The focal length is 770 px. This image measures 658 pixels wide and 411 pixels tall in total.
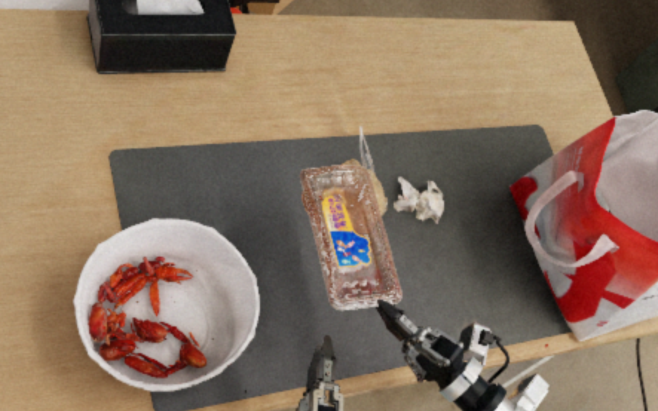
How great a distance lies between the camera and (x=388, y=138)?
133.2 cm

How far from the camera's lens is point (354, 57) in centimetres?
139.3

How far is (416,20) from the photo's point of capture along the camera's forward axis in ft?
4.866

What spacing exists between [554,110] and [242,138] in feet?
2.083

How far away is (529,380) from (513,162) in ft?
1.689

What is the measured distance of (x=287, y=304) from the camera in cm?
113.7

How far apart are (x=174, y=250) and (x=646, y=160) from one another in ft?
2.706

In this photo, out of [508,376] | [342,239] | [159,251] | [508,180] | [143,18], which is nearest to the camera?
[342,239]

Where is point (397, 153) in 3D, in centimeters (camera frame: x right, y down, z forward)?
(11.8, -8.9, 132.4)

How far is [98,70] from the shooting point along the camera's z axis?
121.0 cm

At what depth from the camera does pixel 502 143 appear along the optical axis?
141.1 centimetres

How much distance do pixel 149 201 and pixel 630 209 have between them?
848 millimetres

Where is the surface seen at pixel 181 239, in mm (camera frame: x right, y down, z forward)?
(-203, 48, 1073)

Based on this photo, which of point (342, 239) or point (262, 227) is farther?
point (262, 227)

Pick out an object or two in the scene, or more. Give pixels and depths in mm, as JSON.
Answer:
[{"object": "white round bowl", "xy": [233, 298], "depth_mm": 1082}, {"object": "clear plastic takeout box", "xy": [364, 267], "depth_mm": 1006}, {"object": "black tissue box", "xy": [159, 36], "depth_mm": 1169}]

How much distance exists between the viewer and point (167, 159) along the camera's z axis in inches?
46.58

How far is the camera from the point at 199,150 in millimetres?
1207

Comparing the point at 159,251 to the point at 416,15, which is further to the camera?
the point at 416,15
